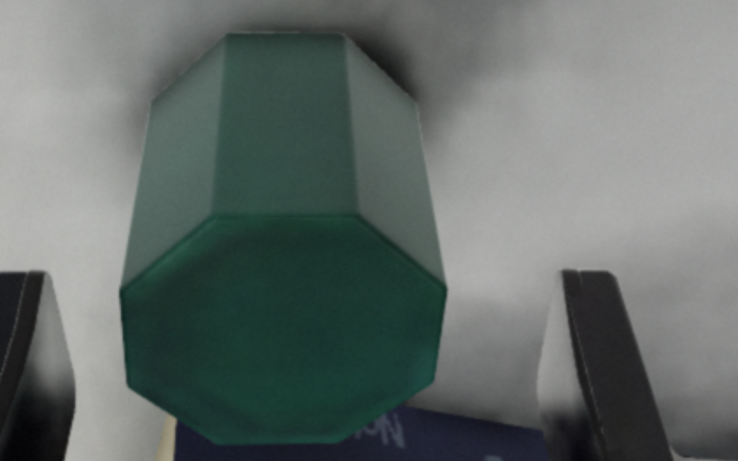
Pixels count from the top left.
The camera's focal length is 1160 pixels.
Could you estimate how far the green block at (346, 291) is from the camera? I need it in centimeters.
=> 13.2cm
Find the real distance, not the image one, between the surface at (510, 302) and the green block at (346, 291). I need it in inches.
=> 2.5in
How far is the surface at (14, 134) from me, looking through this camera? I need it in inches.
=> 6.5in
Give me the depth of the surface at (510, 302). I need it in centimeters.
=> 18.9cm
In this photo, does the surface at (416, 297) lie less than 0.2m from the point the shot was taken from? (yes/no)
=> Yes
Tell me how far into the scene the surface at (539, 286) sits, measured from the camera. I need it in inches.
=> 7.4in
